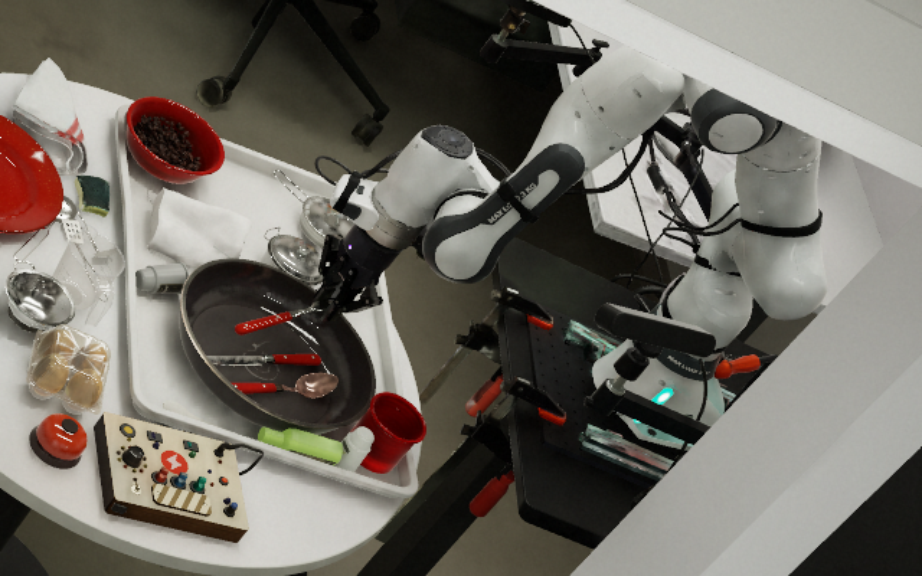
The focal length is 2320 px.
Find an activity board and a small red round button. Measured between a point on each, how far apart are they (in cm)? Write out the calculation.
Activity board: at (183, 483), depth ≈ 296.6 cm
Small red round button: at (55, 435), depth ≈ 289.6 cm
Offset across the image ≈ 16.5 cm
Depth offset = 296.6 - 289.6 = 7.0 cm
Straight-line distance = sqrt(offset across the image^2 + depth offset^2) = sqrt(16.5^2 + 7.0^2) = 17.9 cm
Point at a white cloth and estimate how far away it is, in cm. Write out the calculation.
Position in the image: (179, 222)
Edge pixels: (151, 218), (241, 248)
Size in the image = sqrt((241 - 151)^2 + (248 - 218)^2) = 95 px
True size ≈ 13.7 cm
Distance from the camera = focal length * true size / size in the image = 2320 * 13.7 / 95 = 334.6 cm
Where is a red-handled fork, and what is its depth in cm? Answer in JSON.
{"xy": [261, 321], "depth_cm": 321.6}
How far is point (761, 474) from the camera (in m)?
1.531
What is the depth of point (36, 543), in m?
3.850
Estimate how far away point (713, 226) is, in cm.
325.4
